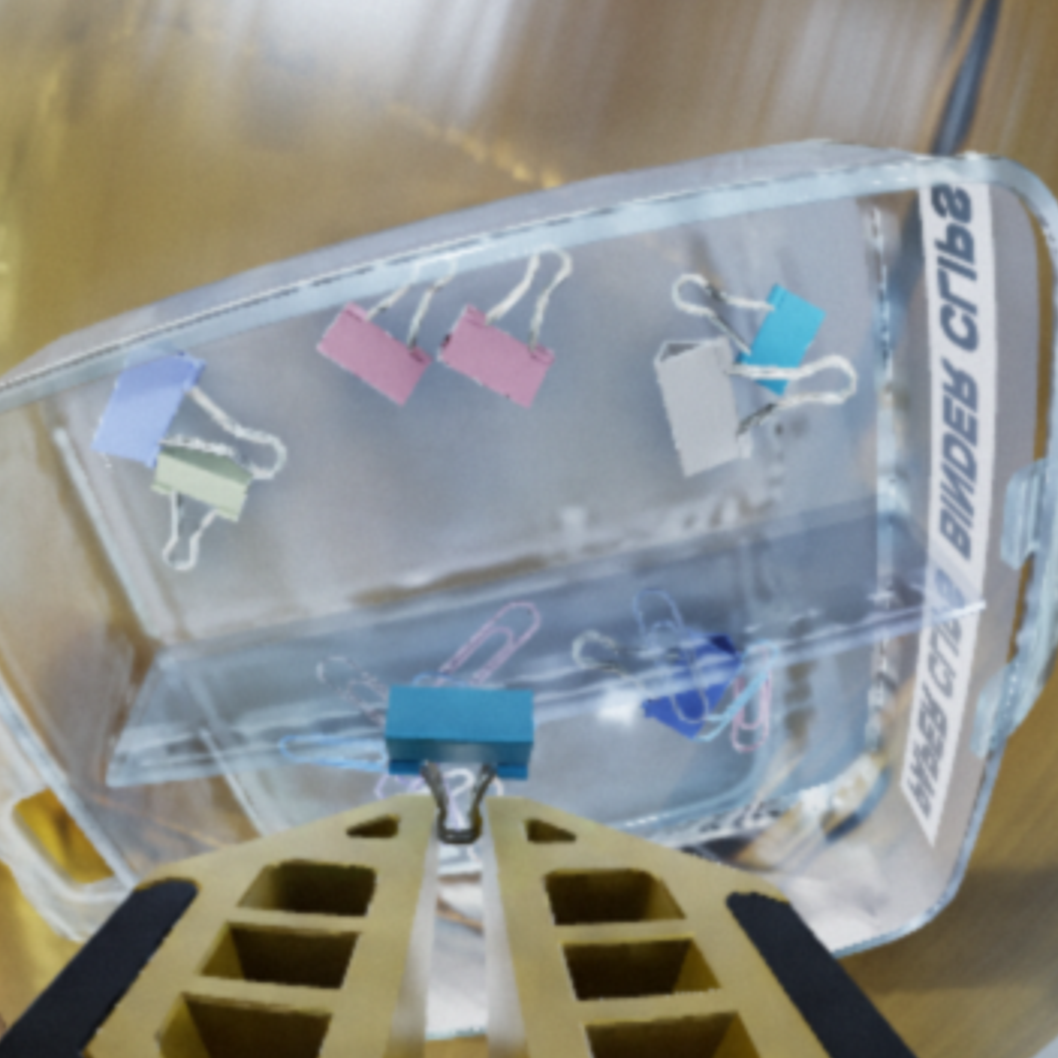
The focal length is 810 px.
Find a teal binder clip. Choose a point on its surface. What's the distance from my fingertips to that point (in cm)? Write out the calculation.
Where the fingertips would meet: pixel (457, 825), depth ~ 9.5 cm
Teal binder clip: pixel (456, 736), depth ~ 7.9 cm
Ahead = object depth - fingertip depth = 7.9 - 9.5 = -1.6 cm
Right of the fingertips ~ -0.1 cm
Down from the fingertips ~ -1.5 cm
Total distance = sqrt(ahead**2 + right**2 + down**2) = sqrt((-1.6)**2 + (-0.1)**2 + (-1.5)**2) = 2.2 cm
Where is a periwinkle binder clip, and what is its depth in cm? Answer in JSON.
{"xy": [128, 414], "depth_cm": 11.8}
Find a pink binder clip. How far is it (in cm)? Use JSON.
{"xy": [363, 354], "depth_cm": 11.6}
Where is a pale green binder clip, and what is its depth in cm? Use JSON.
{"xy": [227, 501], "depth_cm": 12.8}
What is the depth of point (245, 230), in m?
0.115
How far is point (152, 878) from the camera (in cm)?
6.7
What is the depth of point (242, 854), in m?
0.073
